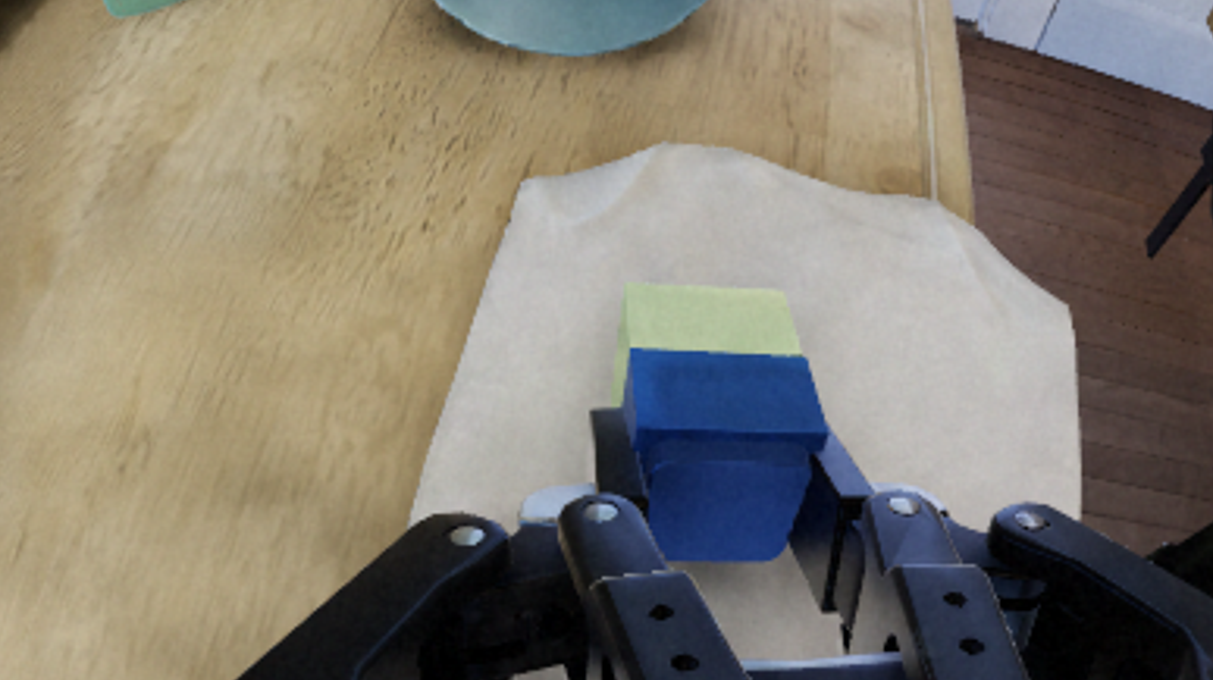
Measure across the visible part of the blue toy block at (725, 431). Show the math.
True size ≈ 3.7 cm
Opposite edges: (725, 351), (725, 560)
Size in pixels = 560 − 351 = 209 px
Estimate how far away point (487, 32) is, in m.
0.240
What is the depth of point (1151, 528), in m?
1.120
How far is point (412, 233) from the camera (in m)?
0.217
